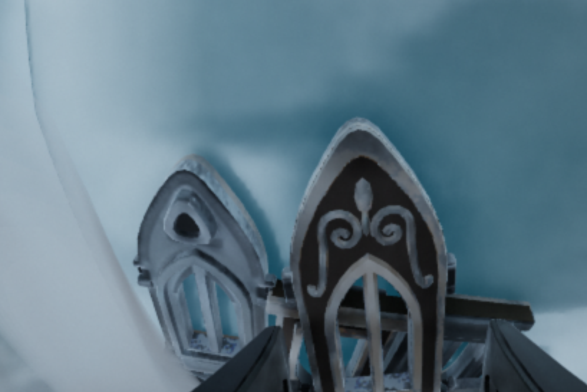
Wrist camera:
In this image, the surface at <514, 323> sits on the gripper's right.
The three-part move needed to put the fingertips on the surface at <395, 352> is 4 millimeters to the right, 20 millimeters down and 19 millimeters forward.
